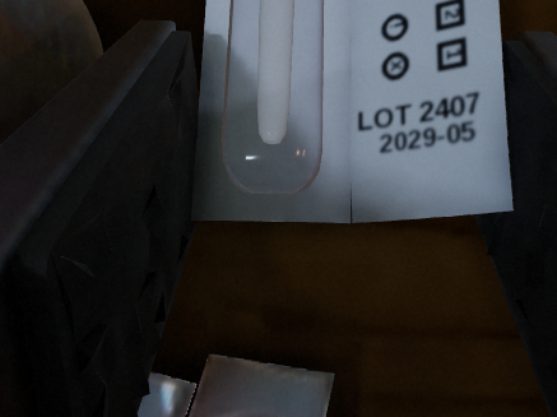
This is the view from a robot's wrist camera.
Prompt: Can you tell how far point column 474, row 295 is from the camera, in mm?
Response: It's roughly 100 millimetres from the lens.

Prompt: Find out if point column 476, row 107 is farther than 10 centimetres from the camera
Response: no

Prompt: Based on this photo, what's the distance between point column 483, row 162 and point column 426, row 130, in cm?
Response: It comes to 0.8 centimetres.

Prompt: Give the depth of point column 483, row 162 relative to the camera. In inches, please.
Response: 2.6 inches from the camera.

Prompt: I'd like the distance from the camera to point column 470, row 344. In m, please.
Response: Approximately 0.099 metres.

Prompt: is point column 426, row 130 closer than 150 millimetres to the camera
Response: yes

